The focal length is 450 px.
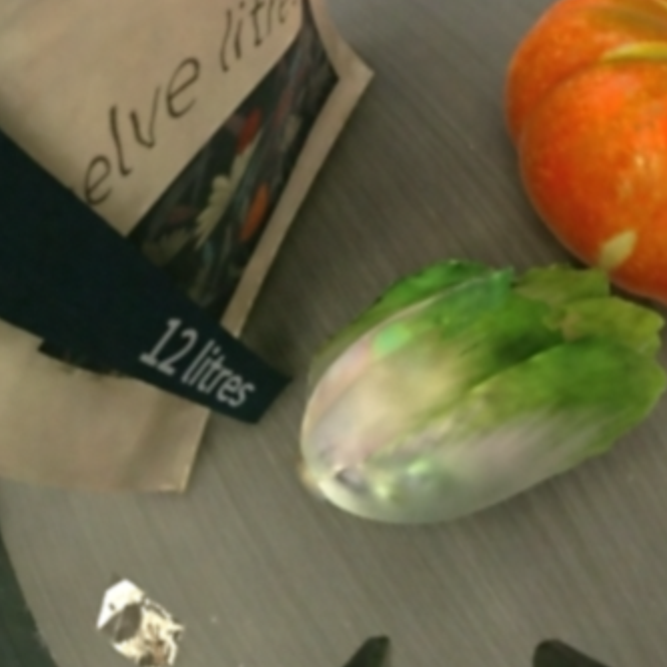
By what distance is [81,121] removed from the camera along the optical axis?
92 millimetres

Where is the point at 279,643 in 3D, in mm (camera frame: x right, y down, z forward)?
(-41, 180, 222)

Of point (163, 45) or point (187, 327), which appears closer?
point (163, 45)

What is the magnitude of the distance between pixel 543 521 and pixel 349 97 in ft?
1.06

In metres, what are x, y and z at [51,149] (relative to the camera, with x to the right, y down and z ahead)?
(-0.069, -0.046, 0.090)

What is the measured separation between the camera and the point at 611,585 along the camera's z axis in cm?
19.0

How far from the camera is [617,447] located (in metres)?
0.21

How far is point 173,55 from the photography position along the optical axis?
3.99 inches

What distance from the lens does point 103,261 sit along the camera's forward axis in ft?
0.39

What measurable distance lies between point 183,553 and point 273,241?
20.5 cm

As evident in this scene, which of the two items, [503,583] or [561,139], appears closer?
[561,139]

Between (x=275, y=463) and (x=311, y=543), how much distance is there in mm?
51

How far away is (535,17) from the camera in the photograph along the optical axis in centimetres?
33.0

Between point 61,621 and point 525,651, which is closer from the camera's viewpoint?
point 525,651

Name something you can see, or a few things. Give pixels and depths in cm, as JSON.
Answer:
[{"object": "beige tote bag", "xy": [185, 49], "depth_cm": 10.3}, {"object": "green leafy vegetable", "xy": [461, 439], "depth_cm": 14.9}]

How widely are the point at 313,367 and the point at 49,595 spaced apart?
0.29 m

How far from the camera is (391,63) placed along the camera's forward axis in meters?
0.33

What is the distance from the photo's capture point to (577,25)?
0.16m
